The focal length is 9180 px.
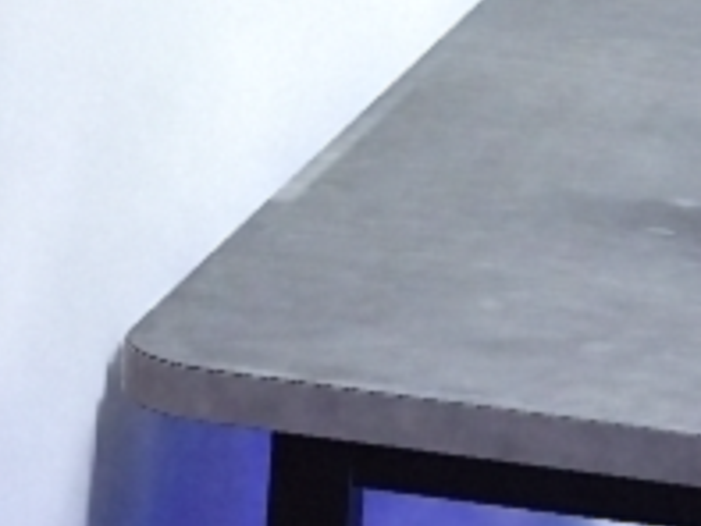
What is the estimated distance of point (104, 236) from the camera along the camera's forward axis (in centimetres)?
435.5

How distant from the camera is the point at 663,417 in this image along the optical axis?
14.212ft

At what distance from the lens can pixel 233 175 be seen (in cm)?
460.0

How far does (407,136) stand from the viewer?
4825 mm

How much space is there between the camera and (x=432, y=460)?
441.9cm

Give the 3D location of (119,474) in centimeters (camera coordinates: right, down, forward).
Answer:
(-11.2, 10.2, 444.4)

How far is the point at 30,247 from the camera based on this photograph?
421.9 cm

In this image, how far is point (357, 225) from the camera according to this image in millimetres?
4639

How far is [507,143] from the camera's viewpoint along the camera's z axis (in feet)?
15.828

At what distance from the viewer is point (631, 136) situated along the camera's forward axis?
4858 mm

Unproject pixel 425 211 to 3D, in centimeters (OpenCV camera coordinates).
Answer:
(3.8, -2.6, 467.6)

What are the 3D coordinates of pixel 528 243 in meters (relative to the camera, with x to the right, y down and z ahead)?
(0.090, -0.010, 4.628)
